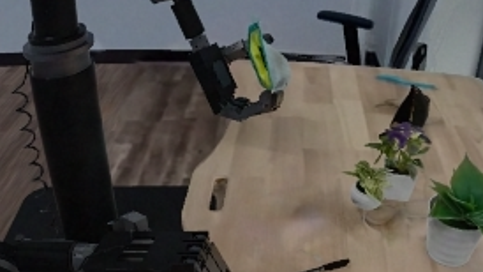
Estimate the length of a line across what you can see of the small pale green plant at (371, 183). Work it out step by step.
Real span ~ 9.5 cm
Edges: (364, 160), (378, 205)
Apparent span = sqrt((378 - 364)**2 + (205 - 160)**2) = 47 px
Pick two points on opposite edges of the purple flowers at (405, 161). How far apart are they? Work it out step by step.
Real span ~ 12.2 cm
Edges: (392, 127), (414, 185)
Apparent span = sqrt((414 - 392)**2 + (185 - 127)**2) = 62 px
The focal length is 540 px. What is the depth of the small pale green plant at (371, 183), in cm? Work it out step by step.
Distance from the camera = focal length * real span / apparent span = 540 * 9.5 / 47 = 109.1 cm
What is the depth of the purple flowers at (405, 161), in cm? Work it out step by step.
Distance from the camera = focal length * real span / apparent span = 540 * 12.2 / 62 = 106.3 cm
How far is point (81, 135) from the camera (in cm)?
115.1
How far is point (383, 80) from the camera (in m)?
1.557
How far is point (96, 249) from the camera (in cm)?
68.6
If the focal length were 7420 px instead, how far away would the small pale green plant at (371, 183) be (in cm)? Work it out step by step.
Distance from the camera = focal length * real span / apparent span = 7420 * 9.5 / 47 = 1499.8 cm
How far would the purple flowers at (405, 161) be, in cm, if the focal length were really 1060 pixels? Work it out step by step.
Distance from the camera = focal length * real span / apparent span = 1060 * 12.2 / 62 = 208.6 cm
